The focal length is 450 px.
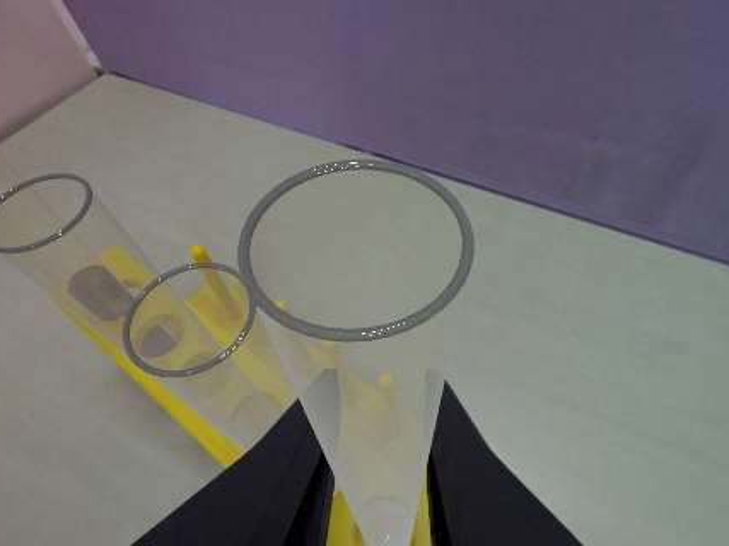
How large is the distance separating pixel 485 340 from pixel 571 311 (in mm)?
64

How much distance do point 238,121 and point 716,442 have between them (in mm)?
459

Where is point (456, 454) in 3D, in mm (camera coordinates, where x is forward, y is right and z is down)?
(66, 14, 27)

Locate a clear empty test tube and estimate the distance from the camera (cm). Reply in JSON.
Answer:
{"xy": [379, 275], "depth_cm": 5.8}

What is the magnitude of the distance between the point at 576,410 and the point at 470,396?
6.3 centimetres

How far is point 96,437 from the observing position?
0.28 meters

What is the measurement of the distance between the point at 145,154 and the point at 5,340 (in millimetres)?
197

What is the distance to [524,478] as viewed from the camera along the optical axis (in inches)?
9.59

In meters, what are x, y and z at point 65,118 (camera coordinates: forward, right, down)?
(0.480, -0.305, -0.158)

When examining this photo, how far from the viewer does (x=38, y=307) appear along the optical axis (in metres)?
0.34

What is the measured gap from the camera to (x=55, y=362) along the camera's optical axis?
1.022 ft

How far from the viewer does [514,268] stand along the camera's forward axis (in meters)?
0.33

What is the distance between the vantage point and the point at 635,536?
223mm

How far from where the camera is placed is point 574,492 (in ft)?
0.78

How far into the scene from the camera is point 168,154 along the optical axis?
0.43 m

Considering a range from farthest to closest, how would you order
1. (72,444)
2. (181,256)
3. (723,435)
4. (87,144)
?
(87,144), (181,256), (72,444), (723,435)

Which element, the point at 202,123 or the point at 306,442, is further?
the point at 202,123

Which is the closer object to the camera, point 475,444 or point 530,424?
point 475,444
